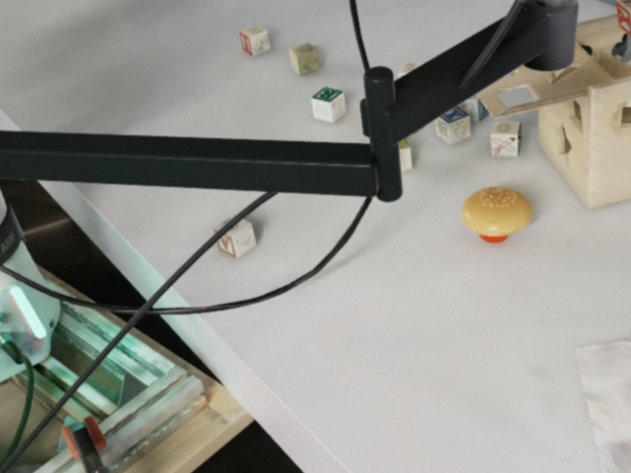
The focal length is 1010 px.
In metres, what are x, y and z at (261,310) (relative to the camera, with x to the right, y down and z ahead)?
(-0.054, 0.074, 1.003)

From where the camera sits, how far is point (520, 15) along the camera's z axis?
1.738 feet

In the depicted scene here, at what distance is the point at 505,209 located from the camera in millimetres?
996

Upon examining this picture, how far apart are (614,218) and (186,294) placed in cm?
44.9

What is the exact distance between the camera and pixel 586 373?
87.1 cm

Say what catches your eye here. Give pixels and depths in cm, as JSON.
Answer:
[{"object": "cream cube", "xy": [505, 140], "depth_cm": 114.4}, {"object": "mushroom shaped toy", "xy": [487, 205], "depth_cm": 100.3}, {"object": "wooden shape sorter box", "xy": [570, 124], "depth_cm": 105.2}]

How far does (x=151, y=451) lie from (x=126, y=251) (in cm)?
26.2

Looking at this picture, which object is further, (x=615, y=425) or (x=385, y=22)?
(x=385, y=22)

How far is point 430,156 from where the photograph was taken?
1182 mm

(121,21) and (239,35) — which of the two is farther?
(121,21)

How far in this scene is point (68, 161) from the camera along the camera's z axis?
0.531m

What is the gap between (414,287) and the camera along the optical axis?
3.276 ft

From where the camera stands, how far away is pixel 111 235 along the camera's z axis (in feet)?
3.884

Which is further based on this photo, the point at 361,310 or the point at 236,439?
the point at 236,439

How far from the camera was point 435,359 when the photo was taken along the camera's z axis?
0.914 m

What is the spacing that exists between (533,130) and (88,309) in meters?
0.554

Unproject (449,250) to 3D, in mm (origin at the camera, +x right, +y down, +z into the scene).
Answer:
(138, 15, 1037)

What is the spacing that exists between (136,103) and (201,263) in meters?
0.392
